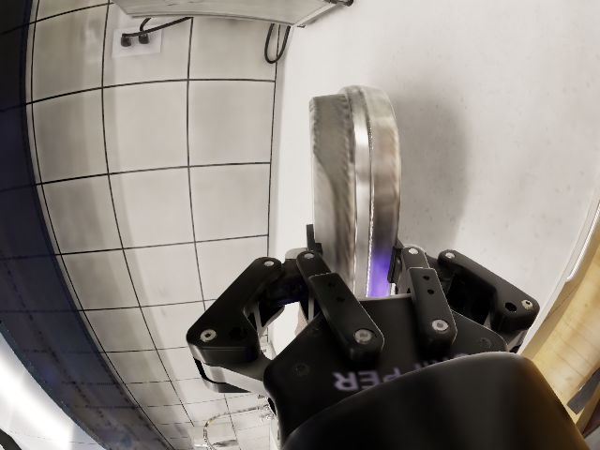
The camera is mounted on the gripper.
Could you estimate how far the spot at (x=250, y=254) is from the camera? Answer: The depth is 30.2 inches.
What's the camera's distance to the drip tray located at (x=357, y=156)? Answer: Somewhere near 5.0 inches.
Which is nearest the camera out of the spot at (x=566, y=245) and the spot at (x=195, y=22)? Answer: The spot at (x=566, y=245) is closer.
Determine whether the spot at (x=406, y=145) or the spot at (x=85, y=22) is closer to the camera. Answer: The spot at (x=406, y=145) is in front.
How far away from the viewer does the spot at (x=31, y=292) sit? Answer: That's 16.0 inches.
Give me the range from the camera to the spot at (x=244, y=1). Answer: Around 10.5 inches.
